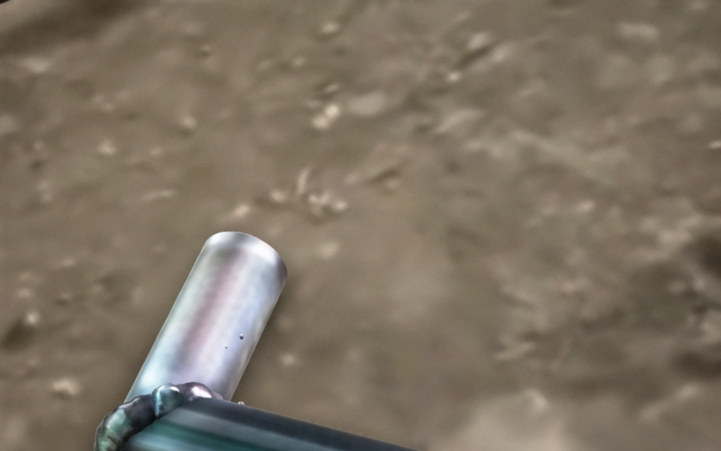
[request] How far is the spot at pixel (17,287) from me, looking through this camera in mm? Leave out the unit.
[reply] 512
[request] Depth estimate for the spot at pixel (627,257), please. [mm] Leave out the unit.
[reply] 501
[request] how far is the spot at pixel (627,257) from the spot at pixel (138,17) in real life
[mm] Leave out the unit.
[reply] 143
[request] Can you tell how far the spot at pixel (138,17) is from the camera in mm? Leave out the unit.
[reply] 568
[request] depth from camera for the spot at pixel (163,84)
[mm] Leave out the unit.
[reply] 548
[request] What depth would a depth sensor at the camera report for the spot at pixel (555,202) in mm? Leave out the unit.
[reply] 513
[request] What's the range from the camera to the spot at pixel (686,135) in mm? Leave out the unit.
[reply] 517
